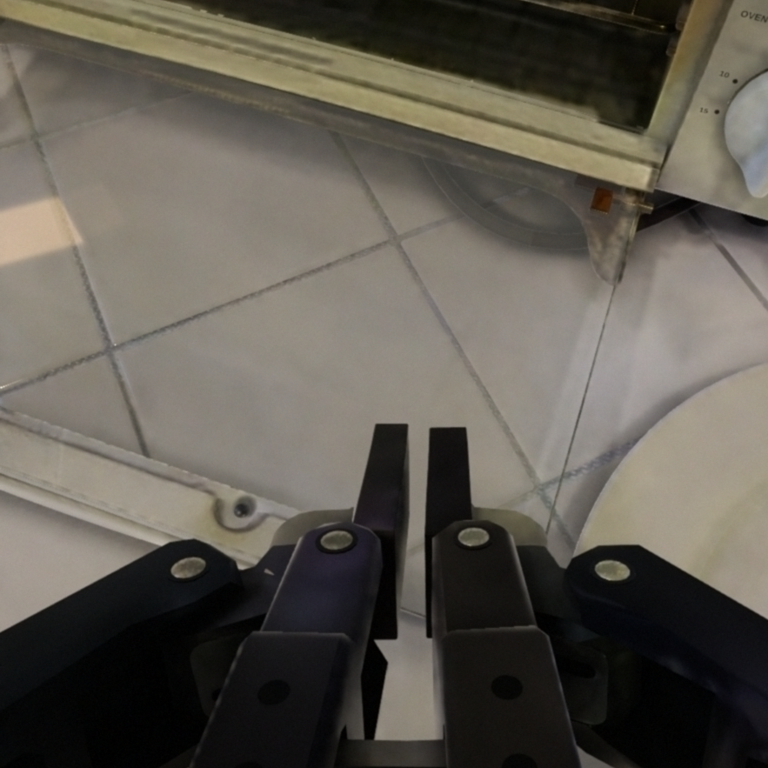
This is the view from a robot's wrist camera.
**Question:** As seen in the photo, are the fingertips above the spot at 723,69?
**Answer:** no

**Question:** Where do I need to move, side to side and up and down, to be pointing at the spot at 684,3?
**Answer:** right by 0.078 metres, then up by 0.096 metres

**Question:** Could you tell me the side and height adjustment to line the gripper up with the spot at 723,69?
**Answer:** right by 0.087 metres, then up by 0.077 metres

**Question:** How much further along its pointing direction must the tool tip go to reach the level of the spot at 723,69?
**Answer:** around 0.103 metres

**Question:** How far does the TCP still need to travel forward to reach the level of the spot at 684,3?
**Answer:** around 0.120 metres

